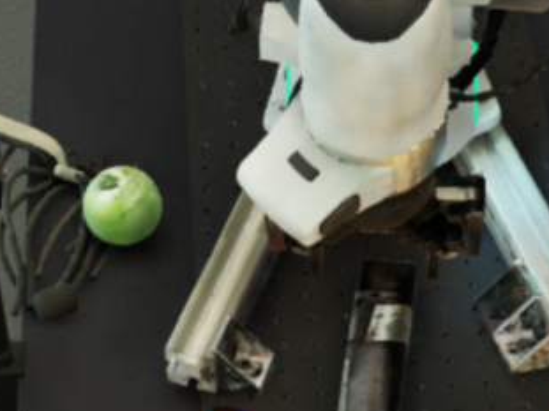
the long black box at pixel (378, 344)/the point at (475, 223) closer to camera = point at (475, 223)
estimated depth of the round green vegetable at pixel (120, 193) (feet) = 5.7
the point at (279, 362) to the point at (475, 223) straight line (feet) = 1.0
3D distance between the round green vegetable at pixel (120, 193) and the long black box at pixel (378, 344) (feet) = 0.8
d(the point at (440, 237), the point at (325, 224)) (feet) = 0.6
